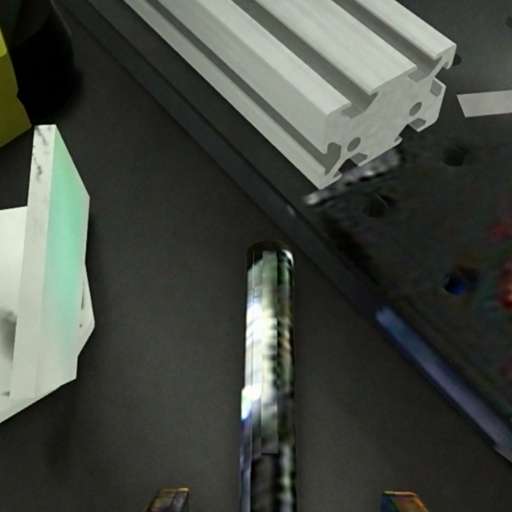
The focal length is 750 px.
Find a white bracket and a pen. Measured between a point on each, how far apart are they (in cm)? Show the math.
White bracket: at (8, 324), depth ≈ 16.1 cm
Pen: at (264, 442), depth ≈ 13.8 cm
Difference in the image plane ≈ 5.8 cm
Depth difference = 16.1 - 13.8 = 2.3 cm
Total distance = sqrt(difference in the image plane^2 + depth difference^2) = sqrt(5.8^2 + 2.3^2) = 6.2 cm
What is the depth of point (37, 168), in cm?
14.4
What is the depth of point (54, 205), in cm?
14.4
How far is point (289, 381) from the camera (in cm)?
14.9
